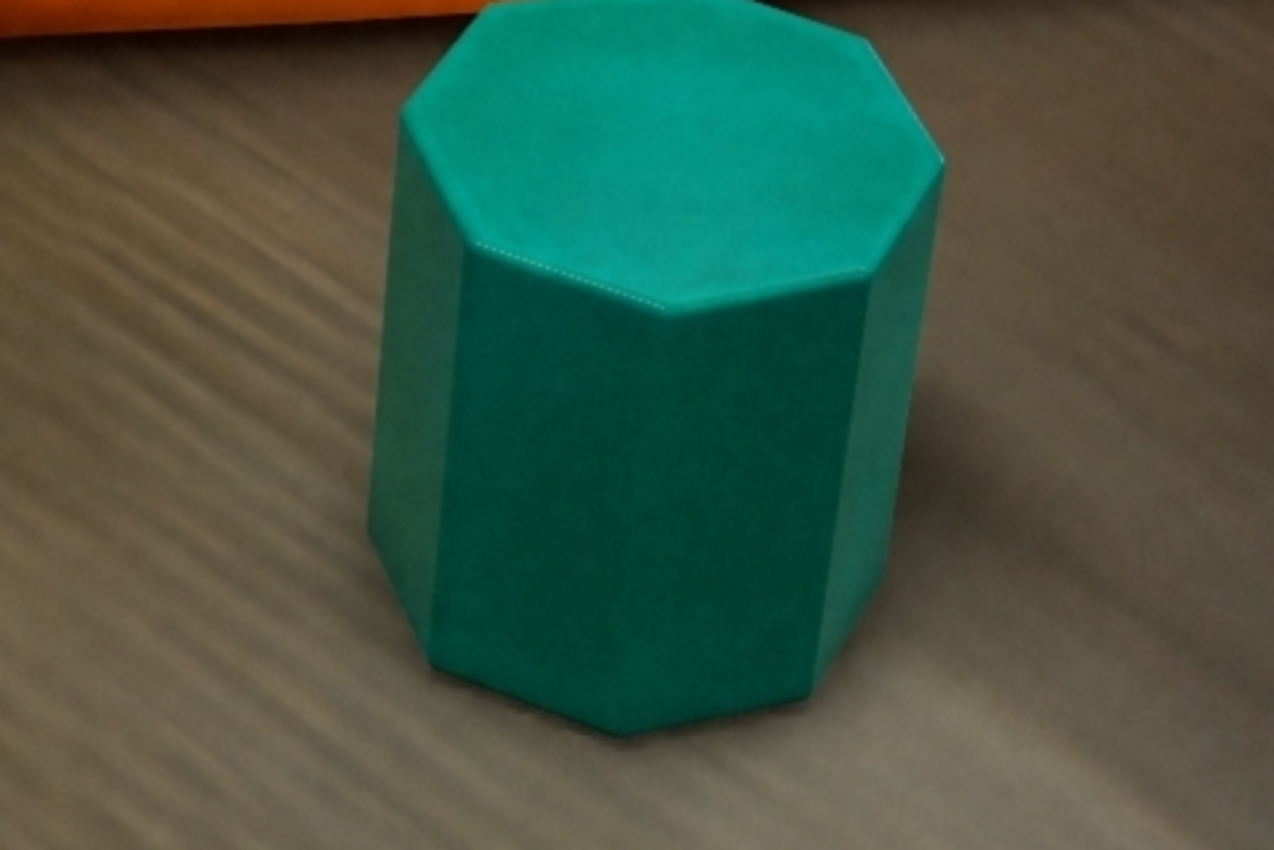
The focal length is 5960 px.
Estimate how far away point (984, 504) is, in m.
0.46
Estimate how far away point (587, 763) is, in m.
0.44
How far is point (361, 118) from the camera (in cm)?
49.8
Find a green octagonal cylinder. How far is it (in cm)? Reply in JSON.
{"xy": [609, 278], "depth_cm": 41.5}
